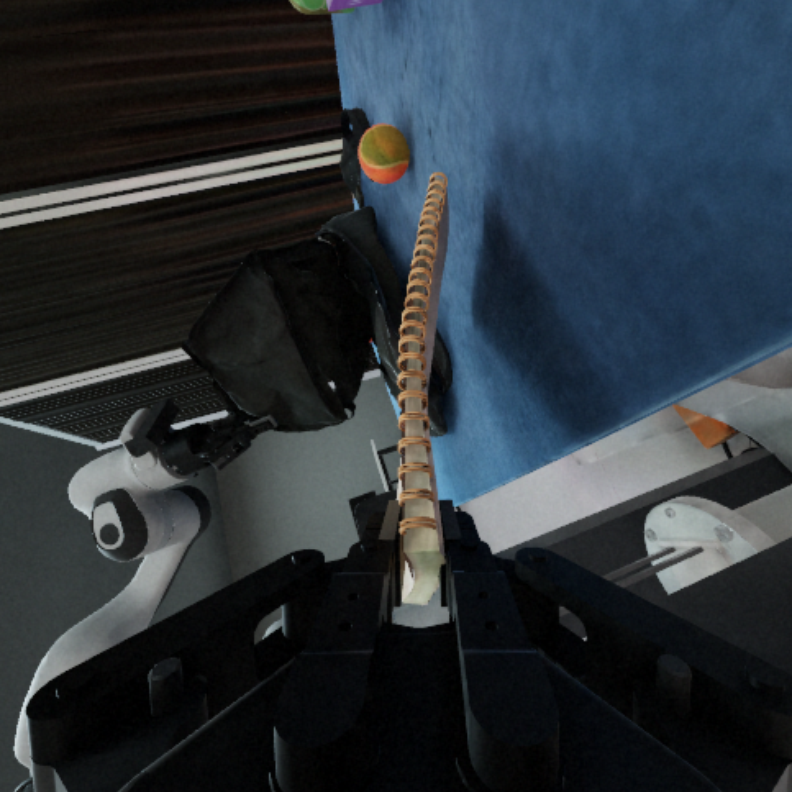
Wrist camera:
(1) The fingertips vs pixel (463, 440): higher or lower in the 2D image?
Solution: In the 2D image, the fingertips appear lower than pixel (463, 440).
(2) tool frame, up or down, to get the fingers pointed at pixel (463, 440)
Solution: In the end effector's frame, the vertical direction toward pixel (463, 440) is down.
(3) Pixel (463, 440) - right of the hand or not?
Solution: Yes
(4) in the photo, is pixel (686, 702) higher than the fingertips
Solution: No.
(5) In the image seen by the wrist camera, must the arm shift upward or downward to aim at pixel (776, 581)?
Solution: Camera frame says down.
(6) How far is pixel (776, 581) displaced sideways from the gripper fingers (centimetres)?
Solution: 23.4 cm to the right to line up with pixel (776, 581).
